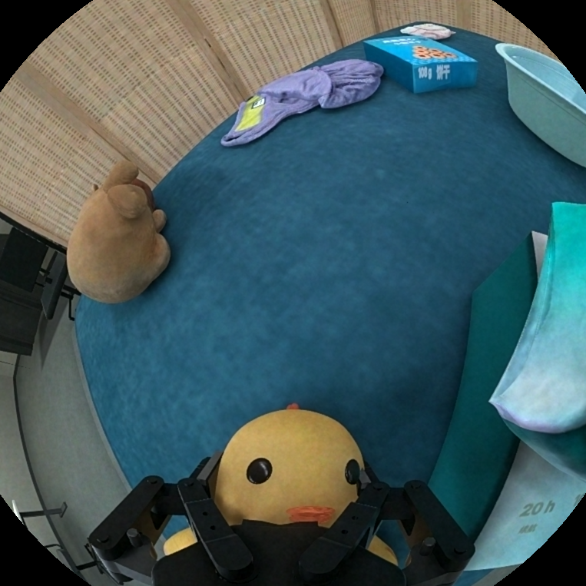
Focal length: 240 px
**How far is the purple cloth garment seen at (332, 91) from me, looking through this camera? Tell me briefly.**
I'd estimate 26.0 cm.

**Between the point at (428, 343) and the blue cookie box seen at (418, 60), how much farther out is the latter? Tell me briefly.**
Roughly 4.1 cm farther from the camera.

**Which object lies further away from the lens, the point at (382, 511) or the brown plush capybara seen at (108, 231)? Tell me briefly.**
Looks like the brown plush capybara seen at (108, 231).

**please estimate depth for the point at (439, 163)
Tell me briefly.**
Approximately 20.1 cm.

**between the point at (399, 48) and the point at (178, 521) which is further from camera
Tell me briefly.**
My answer is the point at (399, 48).

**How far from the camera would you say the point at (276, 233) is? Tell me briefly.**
That's 23.5 cm.

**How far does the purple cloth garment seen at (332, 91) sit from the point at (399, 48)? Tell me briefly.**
They're about 16.6 cm apart.

